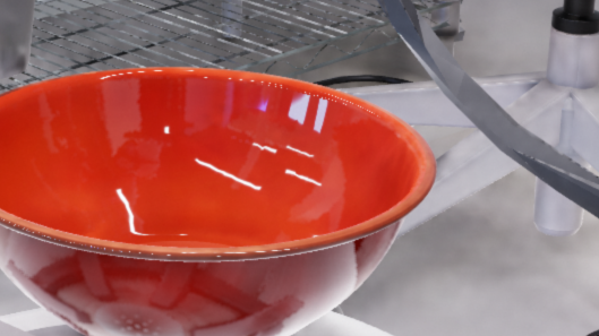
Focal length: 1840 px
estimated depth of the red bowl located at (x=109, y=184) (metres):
0.649
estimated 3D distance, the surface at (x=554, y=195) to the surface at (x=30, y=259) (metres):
1.204
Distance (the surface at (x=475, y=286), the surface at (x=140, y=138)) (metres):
1.069
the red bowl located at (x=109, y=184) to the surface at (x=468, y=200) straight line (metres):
1.259
